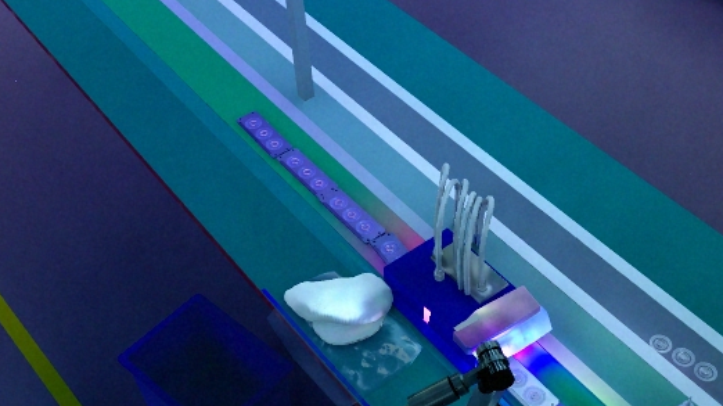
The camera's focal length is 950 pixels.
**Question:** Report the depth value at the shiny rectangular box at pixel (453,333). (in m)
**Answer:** roughly 2.31m

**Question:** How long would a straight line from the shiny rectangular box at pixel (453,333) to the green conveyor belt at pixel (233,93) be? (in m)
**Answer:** roughly 1.25m

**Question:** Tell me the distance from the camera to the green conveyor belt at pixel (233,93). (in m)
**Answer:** roughly 3.13m

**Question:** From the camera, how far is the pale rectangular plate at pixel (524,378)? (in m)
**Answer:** roughly 2.31m

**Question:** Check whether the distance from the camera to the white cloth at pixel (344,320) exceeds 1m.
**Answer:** yep

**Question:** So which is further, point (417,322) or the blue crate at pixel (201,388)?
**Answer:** the blue crate at pixel (201,388)

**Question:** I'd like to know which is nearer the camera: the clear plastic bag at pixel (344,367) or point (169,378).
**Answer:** the clear plastic bag at pixel (344,367)

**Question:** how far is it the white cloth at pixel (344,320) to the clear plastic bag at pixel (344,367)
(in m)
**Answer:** roughly 0.13m

